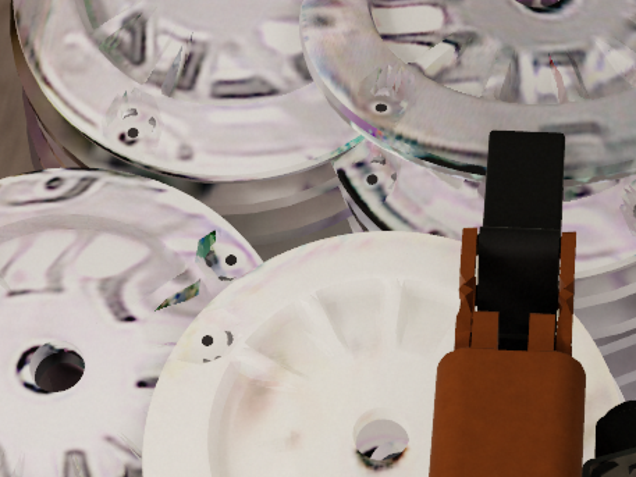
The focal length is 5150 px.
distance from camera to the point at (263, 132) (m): 1.56
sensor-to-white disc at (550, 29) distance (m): 1.51
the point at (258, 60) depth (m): 1.57
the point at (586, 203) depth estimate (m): 1.54
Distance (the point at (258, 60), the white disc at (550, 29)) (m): 0.10
